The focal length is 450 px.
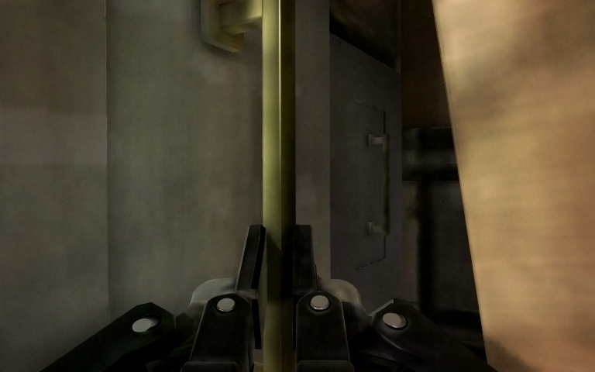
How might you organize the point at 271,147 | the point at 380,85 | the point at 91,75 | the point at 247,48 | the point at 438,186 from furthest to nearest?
the point at 438,186
the point at 380,85
the point at 247,48
the point at 271,147
the point at 91,75

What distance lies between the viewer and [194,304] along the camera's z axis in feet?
0.404

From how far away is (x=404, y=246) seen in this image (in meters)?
0.910

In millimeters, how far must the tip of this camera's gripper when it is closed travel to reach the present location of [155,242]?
42

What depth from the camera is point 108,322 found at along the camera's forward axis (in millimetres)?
132

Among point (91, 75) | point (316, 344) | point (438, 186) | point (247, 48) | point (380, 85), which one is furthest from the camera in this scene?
point (438, 186)

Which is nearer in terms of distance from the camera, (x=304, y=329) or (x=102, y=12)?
(x=304, y=329)

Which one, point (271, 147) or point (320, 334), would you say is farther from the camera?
point (271, 147)

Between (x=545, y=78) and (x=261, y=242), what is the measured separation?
10.5 cm

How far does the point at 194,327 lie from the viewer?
115 mm

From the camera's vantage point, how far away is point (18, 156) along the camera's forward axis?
0.354ft

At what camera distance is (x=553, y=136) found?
0.473ft

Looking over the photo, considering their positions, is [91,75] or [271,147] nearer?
[91,75]

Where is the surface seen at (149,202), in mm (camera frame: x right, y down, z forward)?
(-47, 5, 144)

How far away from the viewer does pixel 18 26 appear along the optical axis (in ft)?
0.354

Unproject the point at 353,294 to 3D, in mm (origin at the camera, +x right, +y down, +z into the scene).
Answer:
(16, 30, 126)

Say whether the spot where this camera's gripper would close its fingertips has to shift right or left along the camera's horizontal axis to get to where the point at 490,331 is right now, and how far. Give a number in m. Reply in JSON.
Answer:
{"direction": "right", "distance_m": 0.073}

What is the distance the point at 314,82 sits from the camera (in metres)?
0.228

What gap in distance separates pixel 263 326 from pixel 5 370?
6.6cm

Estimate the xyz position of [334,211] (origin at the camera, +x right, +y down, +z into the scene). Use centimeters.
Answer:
(4.7, 3.3, 57.6)

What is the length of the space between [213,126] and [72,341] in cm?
8.5

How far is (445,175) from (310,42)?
70.1 centimetres

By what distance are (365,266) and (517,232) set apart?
0.520 metres

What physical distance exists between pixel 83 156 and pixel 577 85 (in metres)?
0.148

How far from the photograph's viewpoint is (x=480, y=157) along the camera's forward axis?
0.157 metres

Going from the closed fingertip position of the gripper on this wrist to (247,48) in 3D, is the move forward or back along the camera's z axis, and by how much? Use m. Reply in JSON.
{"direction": "forward", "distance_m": 0.026}

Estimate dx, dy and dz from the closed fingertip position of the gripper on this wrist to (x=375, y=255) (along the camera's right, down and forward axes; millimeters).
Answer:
(127, 86, 538)
